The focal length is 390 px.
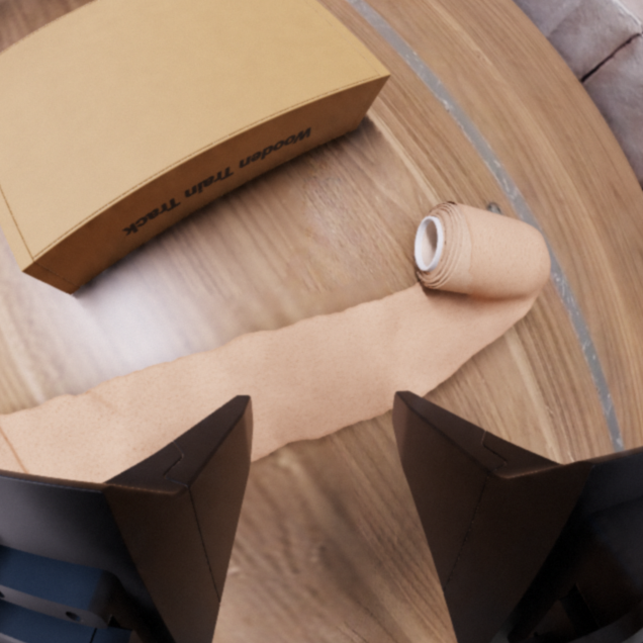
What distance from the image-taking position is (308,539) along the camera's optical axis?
0.21m

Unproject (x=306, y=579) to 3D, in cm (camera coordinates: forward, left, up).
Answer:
(20.4, 0.6, -16.1)

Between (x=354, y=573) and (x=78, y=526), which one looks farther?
(x=354, y=573)

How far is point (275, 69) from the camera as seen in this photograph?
0.549 ft

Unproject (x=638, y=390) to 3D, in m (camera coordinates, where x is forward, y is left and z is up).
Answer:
(0.307, -0.334, -0.064)

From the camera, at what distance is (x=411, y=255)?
24.4cm

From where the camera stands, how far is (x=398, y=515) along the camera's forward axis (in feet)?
0.73

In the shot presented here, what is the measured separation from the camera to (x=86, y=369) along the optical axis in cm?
18.6

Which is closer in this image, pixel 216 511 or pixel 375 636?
pixel 216 511

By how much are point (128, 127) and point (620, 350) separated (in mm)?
423

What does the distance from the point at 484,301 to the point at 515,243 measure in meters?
0.05

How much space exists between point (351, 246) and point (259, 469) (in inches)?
5.62

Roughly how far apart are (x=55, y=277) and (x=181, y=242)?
7.5 centimetres

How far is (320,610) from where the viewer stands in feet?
0.67

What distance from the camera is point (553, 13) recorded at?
31.8 cm

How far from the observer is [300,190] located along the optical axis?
22.9cm

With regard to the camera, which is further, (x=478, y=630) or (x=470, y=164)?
(x=470, y=164)
